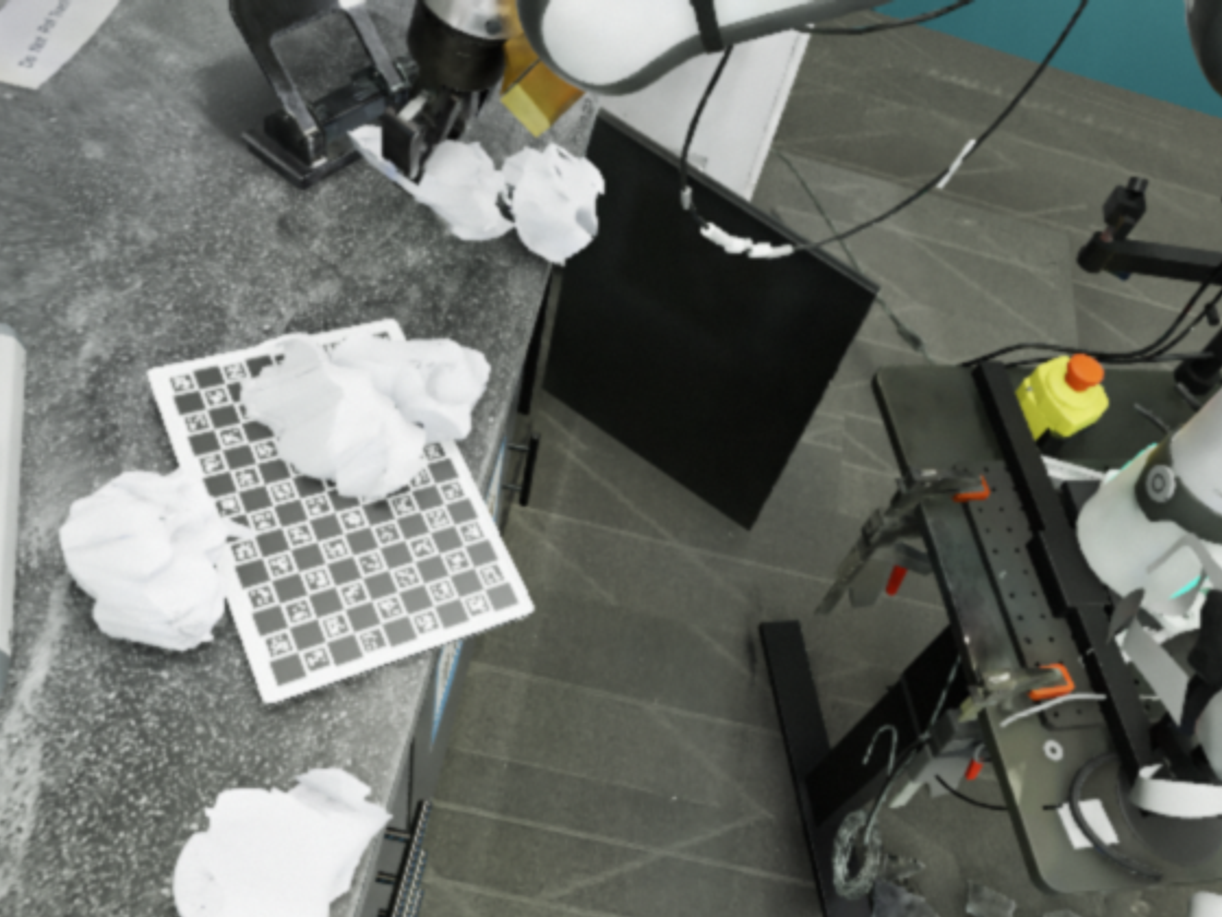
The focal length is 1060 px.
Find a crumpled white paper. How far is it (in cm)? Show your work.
Pixel: (450, 195)
Edge pixels: (414, 198), (462, 142)
Span in the image = √((462 - 414)² + (198 - 142)²) = 74 px
Actual span ≈ 6.0 cm
Distance = focal length × actual span / span in the image = 1060 × 6.0 / 74 = 85.9 cm
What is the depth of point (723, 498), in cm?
181.9
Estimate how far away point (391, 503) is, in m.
0.824
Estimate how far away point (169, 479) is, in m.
0.685
